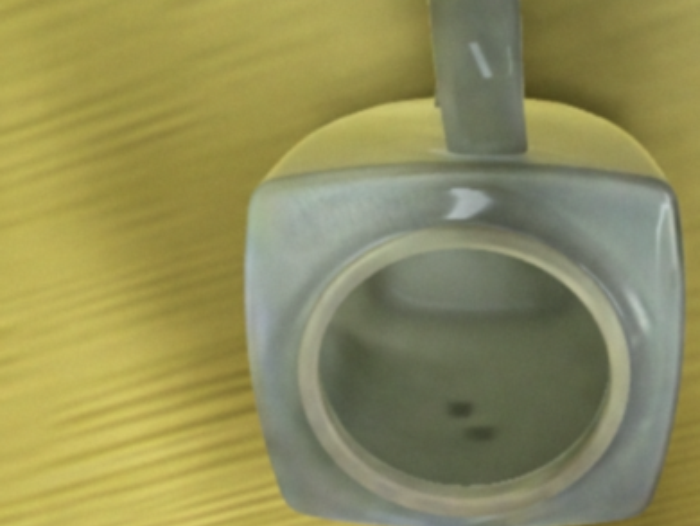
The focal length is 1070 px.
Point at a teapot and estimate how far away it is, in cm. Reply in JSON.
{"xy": [429, 245], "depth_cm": 14.4}
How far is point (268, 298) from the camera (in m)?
0.152
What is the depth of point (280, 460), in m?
0.167
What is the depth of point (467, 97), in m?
0.139
